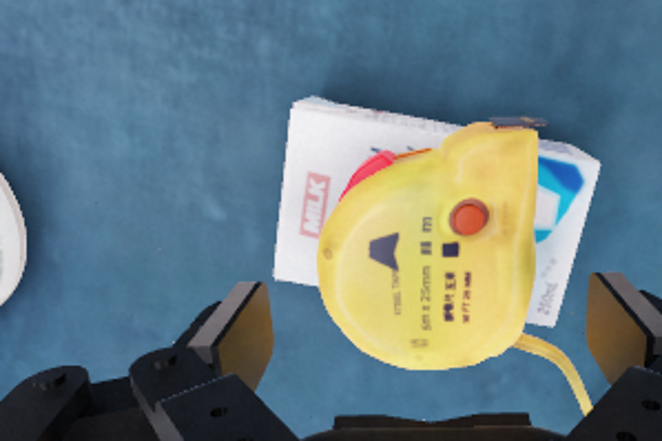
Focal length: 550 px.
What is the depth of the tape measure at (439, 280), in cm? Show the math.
Physical size: about 6.4 cm
Edges: (323, 299), (535, 266)
Size in the image = sqrt((535 - 323)^2 + (299 - 266)^2) = 215 px
Distance from the camera = focal length * physical size / size in the image = 550 * 6.4 / 215 = 16.4 cm
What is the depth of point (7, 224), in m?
0.231
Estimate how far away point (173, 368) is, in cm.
10.1
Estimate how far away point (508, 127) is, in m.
0.156
